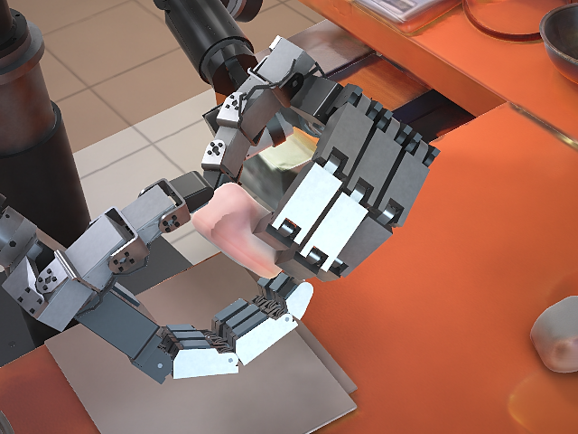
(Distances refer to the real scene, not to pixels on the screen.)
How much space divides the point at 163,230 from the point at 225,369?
14.6 centimetres

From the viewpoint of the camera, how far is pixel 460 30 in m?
1.584

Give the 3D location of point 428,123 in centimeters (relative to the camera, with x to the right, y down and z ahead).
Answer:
(31.5, -21.1, 201.0)

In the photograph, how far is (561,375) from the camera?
1.016 m

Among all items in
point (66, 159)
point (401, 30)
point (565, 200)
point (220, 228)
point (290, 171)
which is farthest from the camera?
point (290, 171)

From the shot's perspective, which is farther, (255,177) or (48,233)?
(255,177)

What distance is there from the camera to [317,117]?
72.1cm

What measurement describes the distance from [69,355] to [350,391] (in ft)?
1.102

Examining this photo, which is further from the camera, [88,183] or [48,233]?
[88,183]

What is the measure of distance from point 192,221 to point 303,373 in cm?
34.8

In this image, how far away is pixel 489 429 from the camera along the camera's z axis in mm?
970

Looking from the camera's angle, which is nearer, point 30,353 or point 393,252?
point 30,353

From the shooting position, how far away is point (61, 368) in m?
1.047

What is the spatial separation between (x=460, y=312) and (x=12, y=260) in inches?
22.88

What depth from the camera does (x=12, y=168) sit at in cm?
126.3

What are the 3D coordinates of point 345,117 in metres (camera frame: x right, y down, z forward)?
(0.043, -0.076, 0.682)

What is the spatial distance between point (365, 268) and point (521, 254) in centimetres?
20.4

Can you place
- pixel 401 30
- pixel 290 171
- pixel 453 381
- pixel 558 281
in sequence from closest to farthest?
pixel 453 381
pixel 558 281
pixel 401 30
pixel 290 171

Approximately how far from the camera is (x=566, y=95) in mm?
1429

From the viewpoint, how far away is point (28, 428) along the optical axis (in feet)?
3.286

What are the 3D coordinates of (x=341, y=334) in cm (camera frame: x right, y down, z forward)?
(6.4, 14.2, 107.5)

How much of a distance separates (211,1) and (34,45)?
0.949ft

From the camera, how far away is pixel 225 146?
2.495 feet
